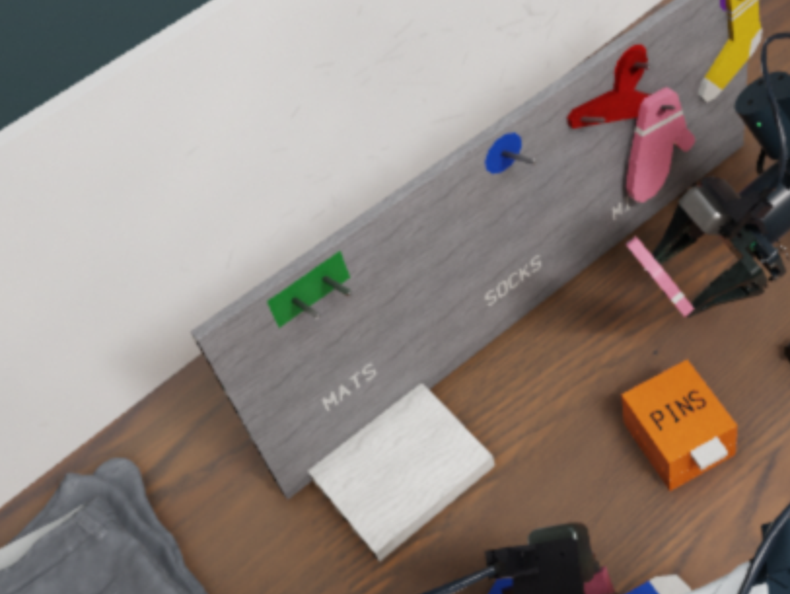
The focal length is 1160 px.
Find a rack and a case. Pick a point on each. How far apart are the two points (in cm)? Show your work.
Rack: at (322, 369), depth ≈ 107.9 cm
Case: at (654, 413), depth ≈ 111.5 cm
Gap across the image ≈ 31.6 cm
Depth gap = 111.5 − 107.9 = 3.6 cm
Distance = √(gap across the image² + depth gap²) = √(31.6² + 3.6²) = 31.8 cm
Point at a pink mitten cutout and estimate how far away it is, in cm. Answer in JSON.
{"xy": [650, 125], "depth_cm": 120.1}
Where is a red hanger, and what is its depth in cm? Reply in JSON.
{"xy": [610, 108], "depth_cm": 115.4}
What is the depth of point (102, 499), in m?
1.16
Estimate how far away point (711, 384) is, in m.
1.20
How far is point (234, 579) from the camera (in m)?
1.11
